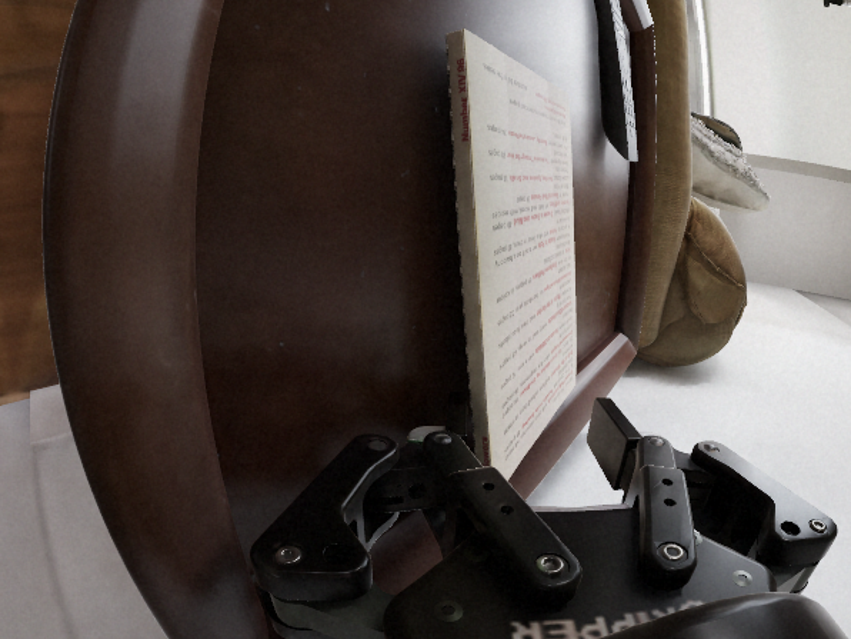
> How far ahead of the fingertips, in the direction they point, is the remote at (x=623, y=129)? Roughly is fine. Don't use digits.
fifteen centimetres
> Should you shift left or right to be lined up with the remote at (x=623, y=129)?
right
> how far left or right do the fingers have to go to be in line with the book at (x=506, y=187)
Roughly is fine. Don't use digits.
one centimetre left
> whats the distance to the point at (x=591, y=478) from the gripper fingers
Roughly is fine. Don't use digits.
twenty-nine centimetres
> Compute the distance along the gripper's forward axis from the finger tips to the point at (x=554, y=322). Roughly is fine. Don't use digits.
six centimetres
